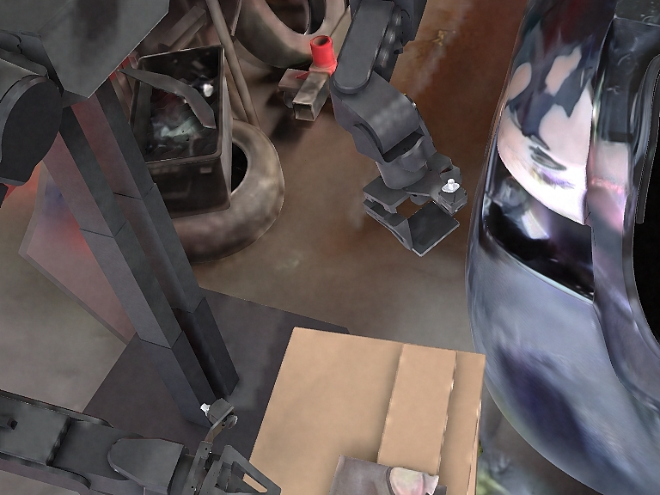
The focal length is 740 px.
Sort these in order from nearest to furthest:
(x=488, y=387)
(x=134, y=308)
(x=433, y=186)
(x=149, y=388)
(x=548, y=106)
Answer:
(x=433, y=186) → (x=548, y=106) → (x=134, y=308) → (x=488, y=387) → (x=149, y=388)

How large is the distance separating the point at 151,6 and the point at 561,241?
734 millimetres

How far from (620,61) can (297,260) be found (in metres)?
1.429

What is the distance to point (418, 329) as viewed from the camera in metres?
2.189

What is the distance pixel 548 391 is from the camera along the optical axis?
132.0 cm

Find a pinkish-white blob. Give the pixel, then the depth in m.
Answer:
(421, 483), 0.942 m

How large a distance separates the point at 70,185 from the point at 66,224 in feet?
2.668

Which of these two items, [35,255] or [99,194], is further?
[35,255]

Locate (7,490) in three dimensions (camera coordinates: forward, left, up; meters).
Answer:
(2.019, 0.878, -0.660)

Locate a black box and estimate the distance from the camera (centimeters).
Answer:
(193, 180), 222.2 centimeters

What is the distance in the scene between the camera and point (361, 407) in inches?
41.91

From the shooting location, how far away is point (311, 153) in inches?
108.38

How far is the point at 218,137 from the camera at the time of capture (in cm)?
218.3

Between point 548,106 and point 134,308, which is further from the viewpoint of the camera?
point 134,308

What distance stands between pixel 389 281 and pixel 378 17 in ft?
4.789

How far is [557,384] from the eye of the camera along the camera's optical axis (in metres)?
1.290

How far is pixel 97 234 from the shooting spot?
4.213 ft

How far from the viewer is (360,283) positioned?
2329 mm

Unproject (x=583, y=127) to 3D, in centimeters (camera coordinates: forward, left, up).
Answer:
(108.7, -37.1, 17.6)
